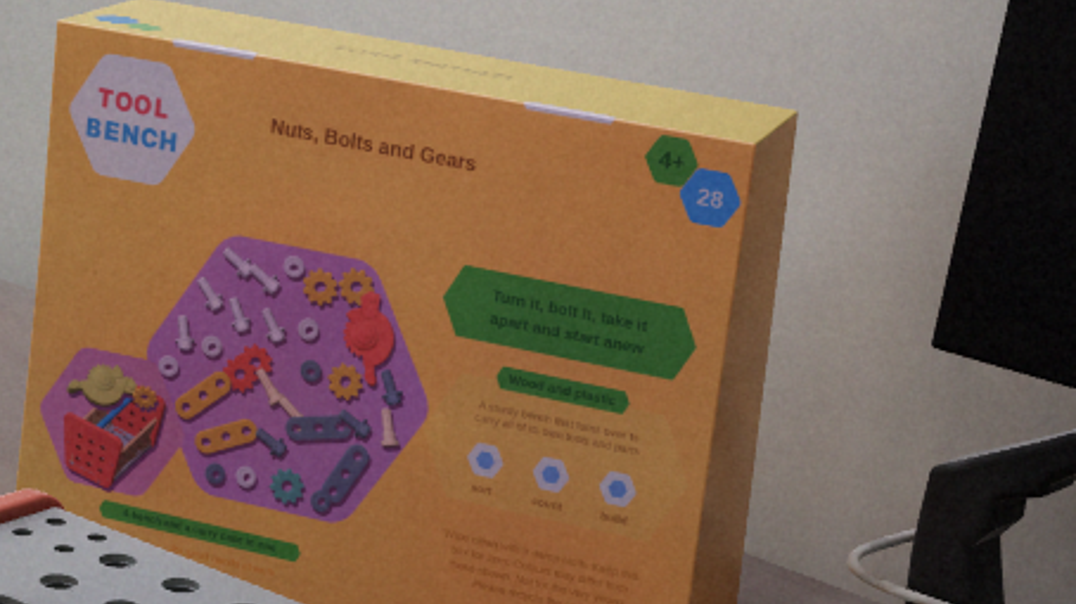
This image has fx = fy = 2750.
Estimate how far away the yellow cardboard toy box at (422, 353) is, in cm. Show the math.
Real size ≈ 39.9 cm
Edge pixels: (36, 286), (760, 412)
Size in the image = sqrt((760 - 36)^2 + (412 - 286)^2) = 735 px
Distance from the camera = focal length * real size / size in the image = 2750 * 39.9 / 735 = 149.3 cm
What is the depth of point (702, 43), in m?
1.698
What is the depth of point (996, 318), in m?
1.379
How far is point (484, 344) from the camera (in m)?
1.430
